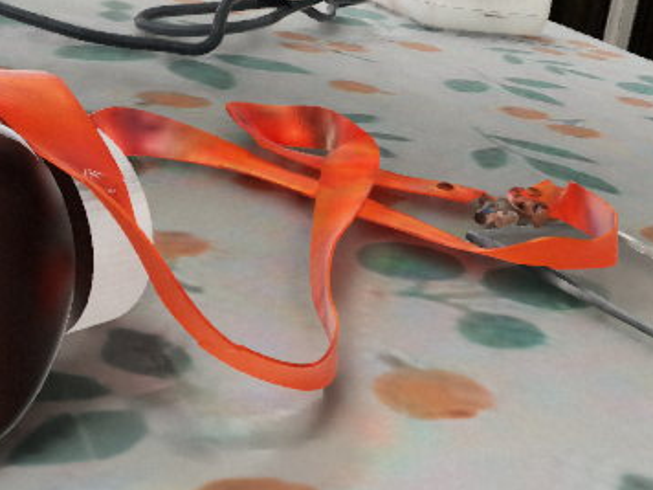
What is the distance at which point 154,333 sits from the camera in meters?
0.269

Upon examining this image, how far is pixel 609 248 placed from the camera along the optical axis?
1.069ft

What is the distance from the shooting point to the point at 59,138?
214 mm

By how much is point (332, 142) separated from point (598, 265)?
124 millimetres

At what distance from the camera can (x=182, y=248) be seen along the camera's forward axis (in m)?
0.320

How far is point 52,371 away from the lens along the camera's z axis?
0.808ft

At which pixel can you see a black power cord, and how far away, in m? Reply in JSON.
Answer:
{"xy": [28, 17], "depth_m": 0.532}

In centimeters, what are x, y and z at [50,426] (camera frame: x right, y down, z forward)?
(-5.0, 3.4, 22.5)

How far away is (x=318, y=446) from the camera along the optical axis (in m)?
0.227

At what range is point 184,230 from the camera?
0.334m

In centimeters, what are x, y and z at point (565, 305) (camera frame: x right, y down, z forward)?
(6.5, 1.6, 31.4)

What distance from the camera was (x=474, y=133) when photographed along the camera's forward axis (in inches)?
19.28

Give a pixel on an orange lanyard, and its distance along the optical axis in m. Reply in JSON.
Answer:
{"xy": [72, 133], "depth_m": 0.216}
